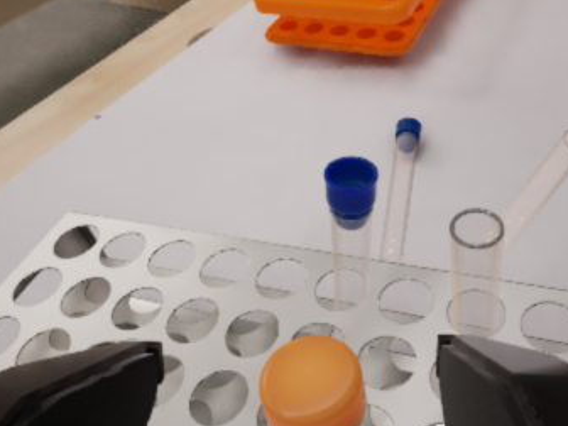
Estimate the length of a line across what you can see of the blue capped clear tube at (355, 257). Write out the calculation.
Physical span ≈ 1.2 cm
Opposite edges: (333, 257), (370, 257)
Apparent span = 370 - 333 = 37 px
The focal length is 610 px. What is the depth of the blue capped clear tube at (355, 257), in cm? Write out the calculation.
Distance = focal length × physical span / apparent span = 610 × 1.2 / 37 = 19.8 cm
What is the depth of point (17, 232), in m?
0.369
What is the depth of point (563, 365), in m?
0.053
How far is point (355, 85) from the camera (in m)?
0.440
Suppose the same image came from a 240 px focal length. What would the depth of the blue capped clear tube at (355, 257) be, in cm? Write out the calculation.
Distance = focal length × physical span / apparent span = 240 × 1.2 / 37 = 7.8 cm
